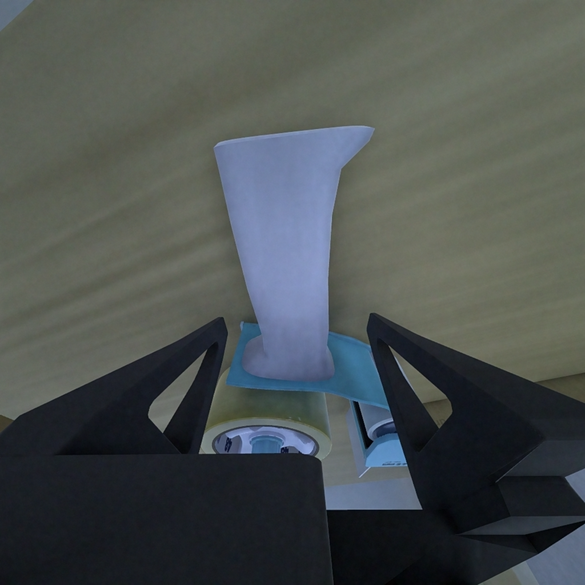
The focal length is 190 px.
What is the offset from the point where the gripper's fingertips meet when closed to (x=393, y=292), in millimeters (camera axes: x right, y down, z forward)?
(67, -18, 14)

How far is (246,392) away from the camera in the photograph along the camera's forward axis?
13.1cm

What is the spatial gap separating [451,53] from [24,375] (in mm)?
375

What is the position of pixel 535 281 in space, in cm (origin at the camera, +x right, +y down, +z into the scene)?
(16.2, -0.7, 12.7)

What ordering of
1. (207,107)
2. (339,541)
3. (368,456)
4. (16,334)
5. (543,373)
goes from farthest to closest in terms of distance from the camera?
(543,373), (16,334), (368,456), (207,107), (339,541)

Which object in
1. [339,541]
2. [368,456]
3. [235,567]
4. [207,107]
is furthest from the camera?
[368,456]

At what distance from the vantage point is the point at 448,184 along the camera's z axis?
0.096 m

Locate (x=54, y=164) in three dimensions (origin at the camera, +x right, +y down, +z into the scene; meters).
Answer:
(-0.114, -0.061, 0.091)

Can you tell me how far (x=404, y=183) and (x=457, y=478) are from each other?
4.60 inches

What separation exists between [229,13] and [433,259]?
14.4 centimetres

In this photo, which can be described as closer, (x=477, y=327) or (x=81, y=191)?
(x=81, y=191)

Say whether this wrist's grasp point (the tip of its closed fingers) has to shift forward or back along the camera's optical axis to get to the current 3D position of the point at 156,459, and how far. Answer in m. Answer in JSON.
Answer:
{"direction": "back", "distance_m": 0.081}

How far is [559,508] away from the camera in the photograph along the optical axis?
0.141ft

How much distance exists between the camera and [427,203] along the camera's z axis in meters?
0.101

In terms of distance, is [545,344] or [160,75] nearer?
[160,75]

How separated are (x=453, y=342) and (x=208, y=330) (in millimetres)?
188

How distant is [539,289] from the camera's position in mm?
130

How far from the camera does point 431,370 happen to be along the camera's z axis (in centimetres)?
6.4

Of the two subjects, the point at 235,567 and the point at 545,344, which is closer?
the point at 235,567

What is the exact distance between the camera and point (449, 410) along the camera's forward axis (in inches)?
7.71

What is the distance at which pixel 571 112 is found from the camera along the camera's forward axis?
0.082 metres

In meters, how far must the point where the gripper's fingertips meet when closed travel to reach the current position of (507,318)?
0.162

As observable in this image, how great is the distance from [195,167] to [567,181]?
0.185 meters

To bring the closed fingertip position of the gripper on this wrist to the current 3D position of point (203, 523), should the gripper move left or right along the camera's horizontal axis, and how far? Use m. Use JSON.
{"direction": "left", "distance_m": 0.016}

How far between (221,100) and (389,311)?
0.494 ft

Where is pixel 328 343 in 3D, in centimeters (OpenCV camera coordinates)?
(2.7, 3.7, 14.0)

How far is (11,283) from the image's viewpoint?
127 millimetres
